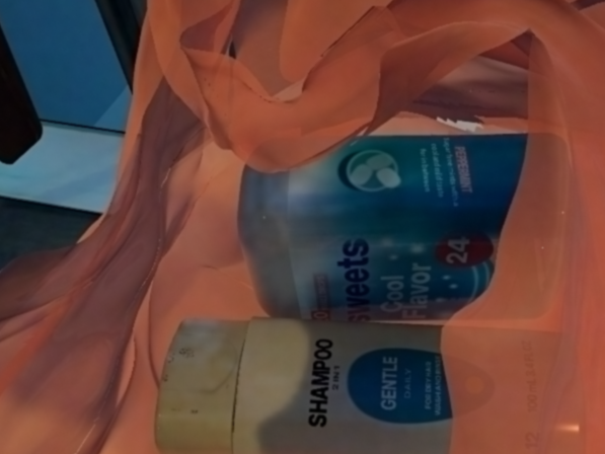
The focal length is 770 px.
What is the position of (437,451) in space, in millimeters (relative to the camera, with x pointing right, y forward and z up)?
(37, 204, -61)

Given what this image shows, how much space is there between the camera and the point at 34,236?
1.666 metres

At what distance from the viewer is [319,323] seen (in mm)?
230

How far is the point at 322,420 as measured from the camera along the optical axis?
20.9 centimetres

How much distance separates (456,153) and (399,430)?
0.080m

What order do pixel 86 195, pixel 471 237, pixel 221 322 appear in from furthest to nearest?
pixel 86 195 > pixel 221 322 > pixel 471 237

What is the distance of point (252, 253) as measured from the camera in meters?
0.219

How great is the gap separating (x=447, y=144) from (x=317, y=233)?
4.7cm

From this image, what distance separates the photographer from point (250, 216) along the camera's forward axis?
0.705 feet

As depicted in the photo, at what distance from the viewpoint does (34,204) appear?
172.1cm

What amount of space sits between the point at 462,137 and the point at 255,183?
62 mm

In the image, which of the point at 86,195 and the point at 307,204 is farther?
the point at 86,195

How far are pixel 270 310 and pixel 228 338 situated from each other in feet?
0.072

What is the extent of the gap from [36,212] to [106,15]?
0.629m

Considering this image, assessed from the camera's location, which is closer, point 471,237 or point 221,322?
point 471,237

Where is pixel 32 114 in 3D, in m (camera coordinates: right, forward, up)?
(-0.045, 0.130, 0.019)

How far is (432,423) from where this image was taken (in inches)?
8.12

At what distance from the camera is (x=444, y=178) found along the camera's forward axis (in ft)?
0.704

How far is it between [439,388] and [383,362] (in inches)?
0.68

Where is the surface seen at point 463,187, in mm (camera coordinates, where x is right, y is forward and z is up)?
(45, 212, 11)

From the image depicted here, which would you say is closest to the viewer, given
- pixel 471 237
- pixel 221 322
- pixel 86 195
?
pixel 471 237

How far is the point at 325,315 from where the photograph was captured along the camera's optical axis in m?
0.244

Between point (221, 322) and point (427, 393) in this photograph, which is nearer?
point (427, 393)
